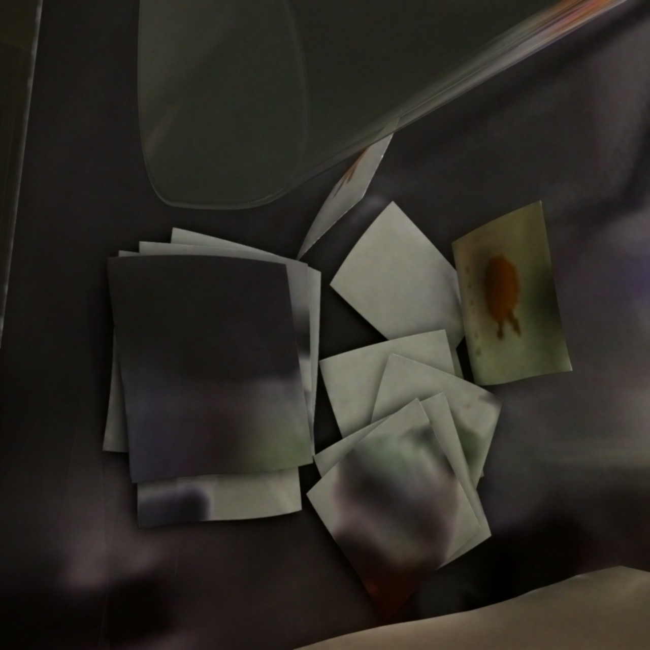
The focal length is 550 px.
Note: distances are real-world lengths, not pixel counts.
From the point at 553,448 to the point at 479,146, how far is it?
0.447ft

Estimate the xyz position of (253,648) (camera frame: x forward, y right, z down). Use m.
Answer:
(0.158, -0.021, 0.093)

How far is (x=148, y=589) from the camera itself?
0.15m

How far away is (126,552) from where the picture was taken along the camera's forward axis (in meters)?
0.14

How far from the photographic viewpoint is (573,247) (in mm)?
268

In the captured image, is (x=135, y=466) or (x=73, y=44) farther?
(x=73, y=44)

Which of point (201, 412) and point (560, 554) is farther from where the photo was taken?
point (560, 554)

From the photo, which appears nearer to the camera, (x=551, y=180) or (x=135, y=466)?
(x=135, y=466)

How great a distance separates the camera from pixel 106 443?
14.1cm

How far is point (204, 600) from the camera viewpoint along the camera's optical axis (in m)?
0.15

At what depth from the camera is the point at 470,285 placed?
21.0cm

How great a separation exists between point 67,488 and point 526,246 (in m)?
0.15

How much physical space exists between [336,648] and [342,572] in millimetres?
32

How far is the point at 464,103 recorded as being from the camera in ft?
0.79

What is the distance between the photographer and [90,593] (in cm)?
13.9

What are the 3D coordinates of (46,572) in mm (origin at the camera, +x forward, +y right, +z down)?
(135, -68, 61)

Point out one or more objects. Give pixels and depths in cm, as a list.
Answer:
- flat rectangular sheet [407, 272]: 20.4 cm

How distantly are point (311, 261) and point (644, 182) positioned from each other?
0.23m
